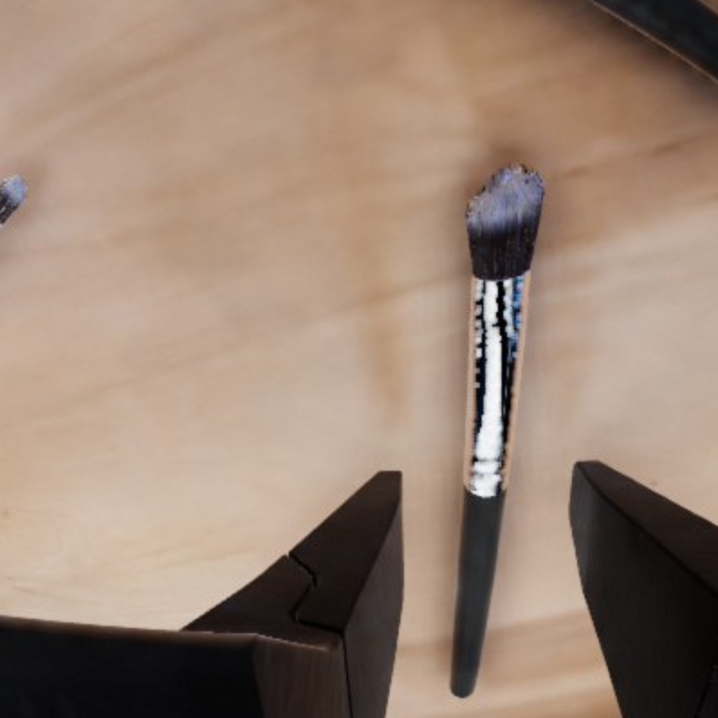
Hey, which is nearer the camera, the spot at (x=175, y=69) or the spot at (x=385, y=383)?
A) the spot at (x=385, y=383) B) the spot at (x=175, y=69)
B
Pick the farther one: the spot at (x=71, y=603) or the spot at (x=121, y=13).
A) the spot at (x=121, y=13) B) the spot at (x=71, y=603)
B
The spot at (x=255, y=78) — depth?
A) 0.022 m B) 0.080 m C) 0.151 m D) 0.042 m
B
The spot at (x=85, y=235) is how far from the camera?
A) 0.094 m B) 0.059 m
A
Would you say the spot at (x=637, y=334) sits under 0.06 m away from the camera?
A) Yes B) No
B
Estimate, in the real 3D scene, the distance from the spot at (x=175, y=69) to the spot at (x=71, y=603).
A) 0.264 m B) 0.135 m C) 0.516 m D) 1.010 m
B
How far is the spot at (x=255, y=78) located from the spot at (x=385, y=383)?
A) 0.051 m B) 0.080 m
A
